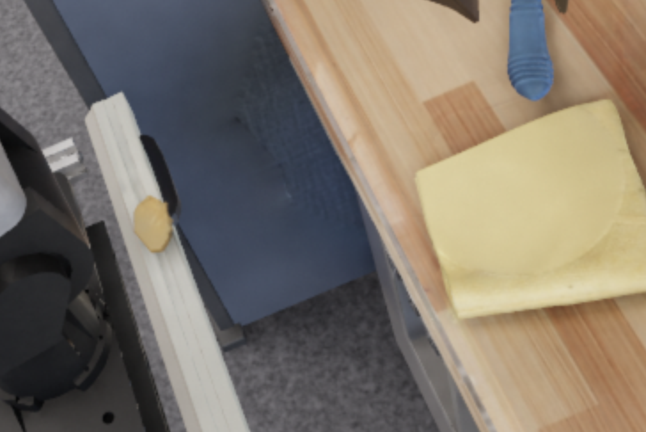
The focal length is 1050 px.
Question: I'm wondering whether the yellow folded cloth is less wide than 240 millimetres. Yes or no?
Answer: Yes

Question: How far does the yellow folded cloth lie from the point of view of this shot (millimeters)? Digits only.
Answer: 505

